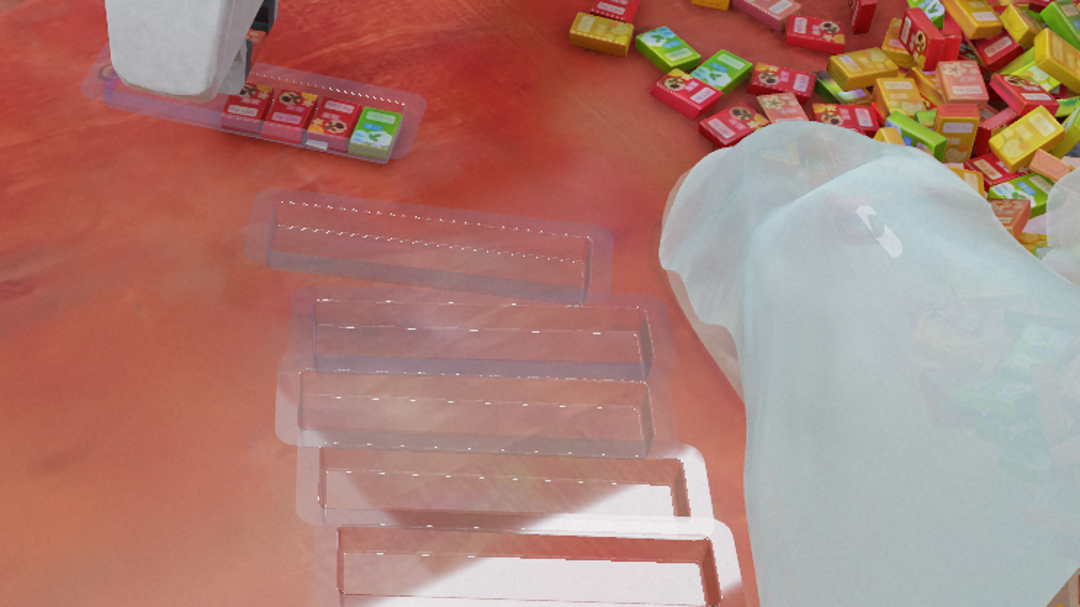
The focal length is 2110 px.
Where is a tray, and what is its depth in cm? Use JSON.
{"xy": [340, 400], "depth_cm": 74.3}
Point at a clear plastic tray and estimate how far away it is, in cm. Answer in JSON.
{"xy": [102, 85], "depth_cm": 85.9}
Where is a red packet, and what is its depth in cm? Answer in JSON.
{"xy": [923, 44], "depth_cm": 87.8}
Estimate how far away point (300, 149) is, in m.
0.851
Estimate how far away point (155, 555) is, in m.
0.688
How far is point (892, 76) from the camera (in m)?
0.888
